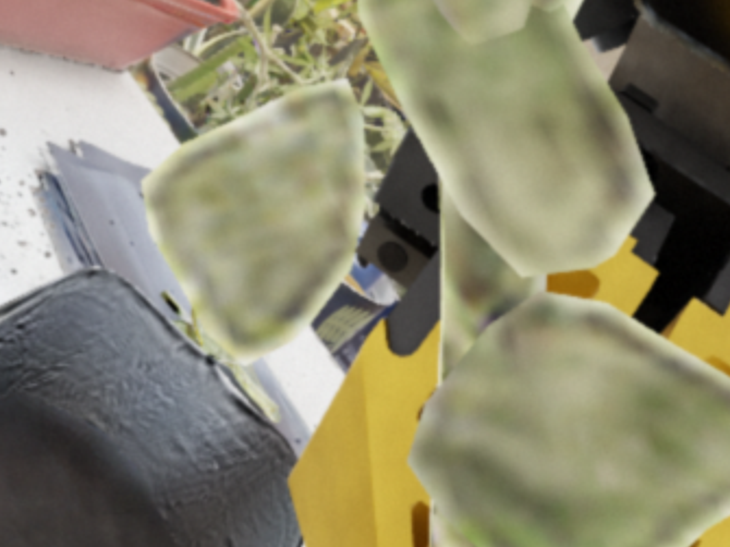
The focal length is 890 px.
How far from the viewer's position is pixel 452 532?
0.217 feet

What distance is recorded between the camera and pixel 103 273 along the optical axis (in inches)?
9.95

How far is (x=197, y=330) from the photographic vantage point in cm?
45.7

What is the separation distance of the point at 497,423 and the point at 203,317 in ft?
0.061

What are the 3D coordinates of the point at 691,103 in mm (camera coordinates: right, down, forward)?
(56, -29, 148)

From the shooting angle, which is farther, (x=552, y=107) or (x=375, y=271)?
(x=375, y=271)

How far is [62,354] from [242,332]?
0.231 m

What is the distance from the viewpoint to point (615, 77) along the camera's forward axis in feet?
0.501

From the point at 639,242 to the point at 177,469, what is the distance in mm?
199

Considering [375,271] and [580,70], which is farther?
[375,271]

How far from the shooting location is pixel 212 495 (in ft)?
0.921

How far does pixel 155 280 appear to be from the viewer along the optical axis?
47.9 centimetres

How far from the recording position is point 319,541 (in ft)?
0.383

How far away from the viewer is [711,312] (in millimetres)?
120

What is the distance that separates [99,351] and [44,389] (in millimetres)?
22

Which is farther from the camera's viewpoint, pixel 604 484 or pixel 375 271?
pixel 375 271

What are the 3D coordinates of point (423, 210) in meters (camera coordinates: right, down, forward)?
(0.011, -0.012, 0.167)

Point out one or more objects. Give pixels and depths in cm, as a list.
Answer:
- green cutting (495, 77): 4.6 cm
